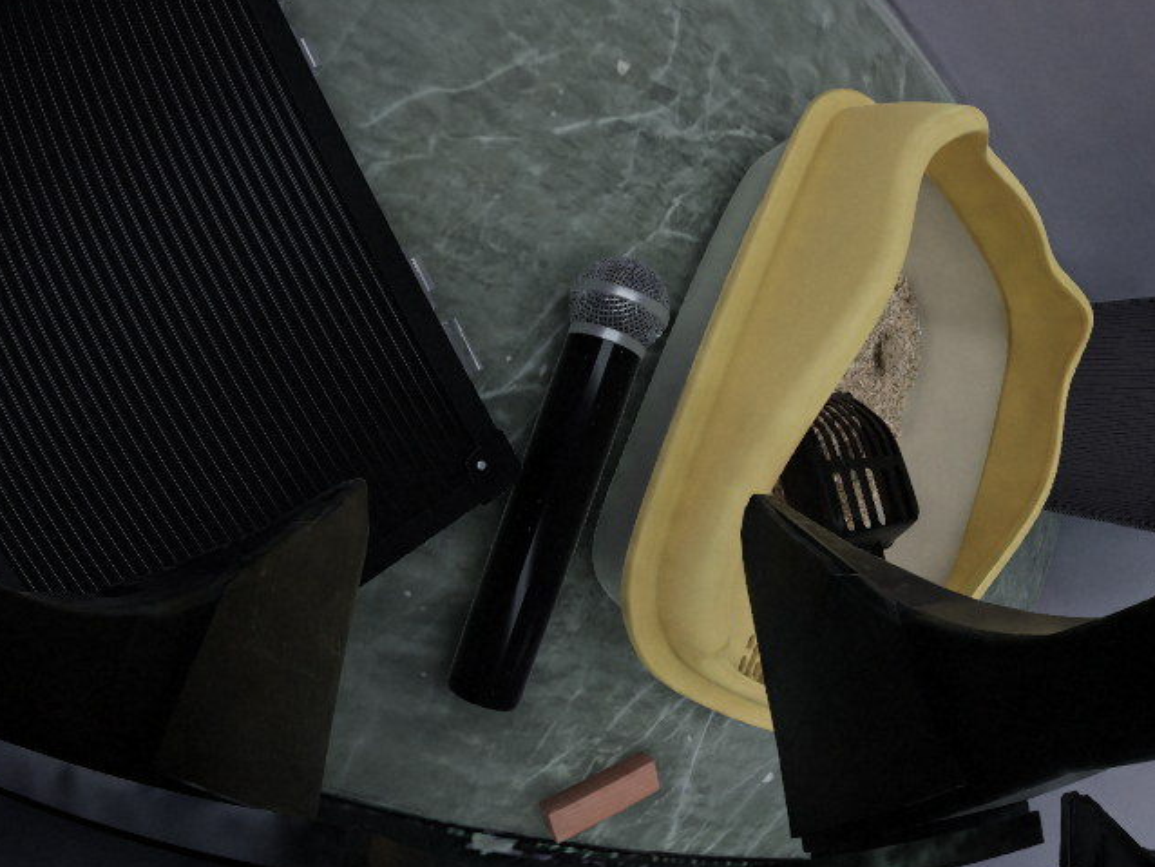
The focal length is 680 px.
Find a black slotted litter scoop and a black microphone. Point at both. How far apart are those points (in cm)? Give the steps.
Black slotted litter scoop: pixel (806, 476), depth ≈ 37.0 cm
Black microphone: pixel (609, 317), depth ≈ 31.4 cm
Offset across the image ≈ 13.8 cm
Depth offset = 37.0 − 31.4 = 5.6 cm
Distance = √(offset across the image² + depth offset²) = √(13.8² + 5.6²) = 14.9 cm
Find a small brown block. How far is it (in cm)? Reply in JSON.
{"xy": [594, 795], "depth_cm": 36.2}
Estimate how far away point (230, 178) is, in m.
0.209
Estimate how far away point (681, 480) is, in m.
0.290
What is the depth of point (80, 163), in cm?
18.0
